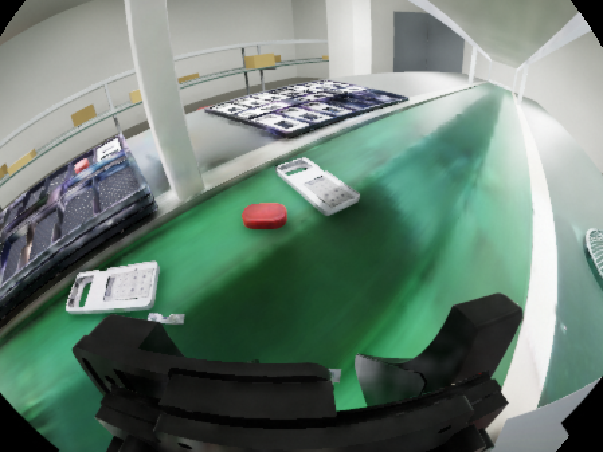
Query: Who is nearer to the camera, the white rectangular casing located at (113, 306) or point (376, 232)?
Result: white rectangular casing located at (113, 306)
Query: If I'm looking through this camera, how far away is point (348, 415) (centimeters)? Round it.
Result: 3
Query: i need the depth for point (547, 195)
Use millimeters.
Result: 323
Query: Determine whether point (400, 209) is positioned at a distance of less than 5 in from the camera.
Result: No.
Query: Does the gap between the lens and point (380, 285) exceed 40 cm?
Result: No.
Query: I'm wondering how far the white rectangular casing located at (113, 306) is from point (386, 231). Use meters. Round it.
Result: 0.32
